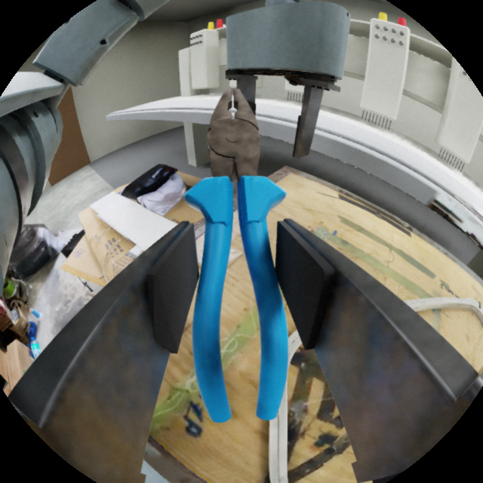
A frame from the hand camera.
fingertips to the blue handled pliers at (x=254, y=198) - 2.6 cm
the point at (x=284, y=178) position wrt fingertips - 8.9 cm right / 3.4 cm up / 25.2 cm forward
up-down alignment to the point at (x=256, y=46), tool frame - 19.6 cm up
fingertip plane to the point at (x=256, y=46) - 11.2 cm
the point at (x=396, y=255) offset from fingertips along pointing direction - 9.0 cm
